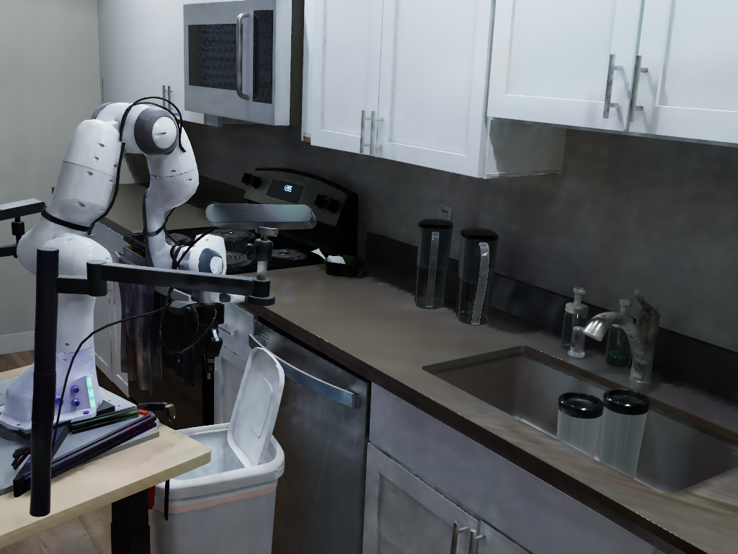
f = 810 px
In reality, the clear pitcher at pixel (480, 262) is 0.10 metres wide.
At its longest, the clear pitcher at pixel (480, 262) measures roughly 0.28 metres.
